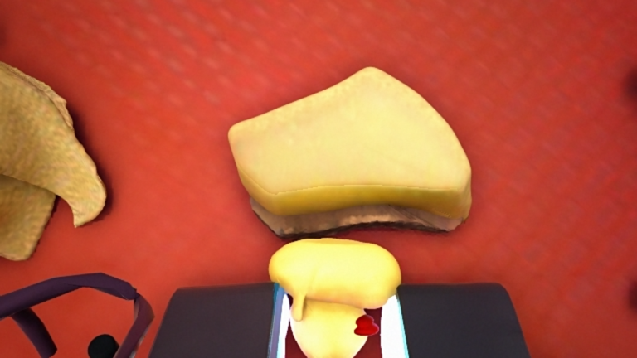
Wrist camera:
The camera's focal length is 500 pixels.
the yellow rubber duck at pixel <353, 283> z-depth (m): 0.12
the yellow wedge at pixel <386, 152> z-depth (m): 0.13
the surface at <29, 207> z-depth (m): 0.15
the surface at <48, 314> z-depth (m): 0.15
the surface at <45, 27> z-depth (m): 0.16
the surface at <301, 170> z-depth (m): 0.13
